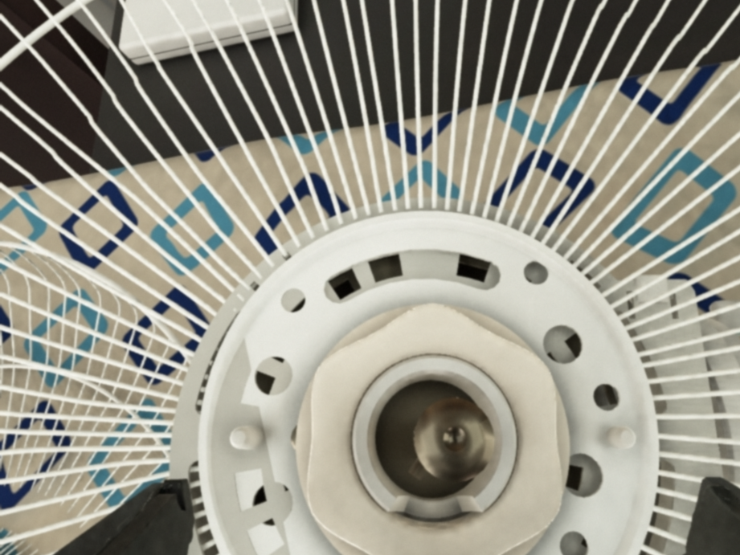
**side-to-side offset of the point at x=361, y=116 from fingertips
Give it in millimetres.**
left 46

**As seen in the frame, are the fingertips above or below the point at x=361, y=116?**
below

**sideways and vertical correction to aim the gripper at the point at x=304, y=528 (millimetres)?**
left 27 and down 33

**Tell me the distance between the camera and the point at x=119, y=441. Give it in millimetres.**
321

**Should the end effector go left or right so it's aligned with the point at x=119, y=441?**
left

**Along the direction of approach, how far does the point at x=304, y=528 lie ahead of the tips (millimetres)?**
25

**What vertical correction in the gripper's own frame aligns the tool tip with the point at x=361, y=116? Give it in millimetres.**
down 23

